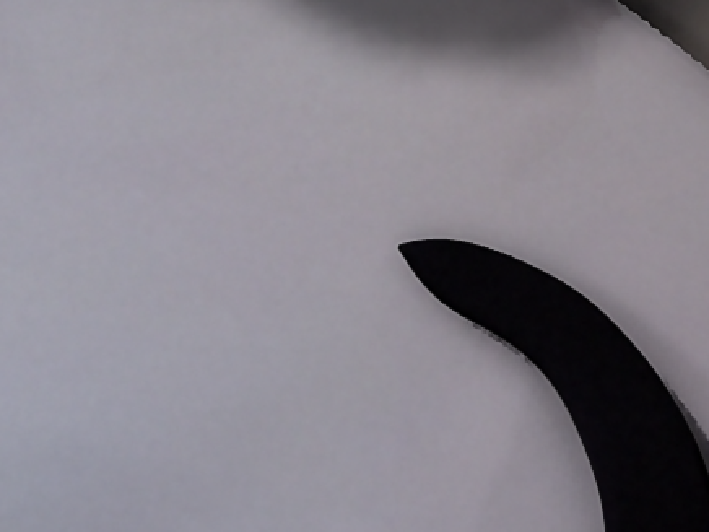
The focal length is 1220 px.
Please verify whether the lens is less than 70 centimetres from the surface at column 187, row 485.
Yes.

does the surface at column 662, row 495 exceed 13 centimetres in distance from the camera
Yes.

Estimate the distance between the camera and the surface at column 225, row 204. A rough figure will do.
That's 41 centimetres.

hey which is further back, the surface at column 500, row 375 or the surface at column 117, row 69
The surface at column 117, row 69 is deeper.

Is it the surface at column 402, row 396 or the surface at column 217, row 134 that's closer to the camera?
The surface at column 402, row 396, by the look of it.

Estimate the real-world distance between the surface at column 187, row 485 and the surface at column 402, row 396. A rough figure will do.
About 7 centimetres.

Could you work out the distance between the surface at column 117, row 69 and the surface at column 662, row 495? A rough figure will do.
Somewhere around 25 centimetres.

Distance between the surface at column 225, row 204 and the surface at column 500, row 375 please
A rough figure will do.
roughly 11 centimetres

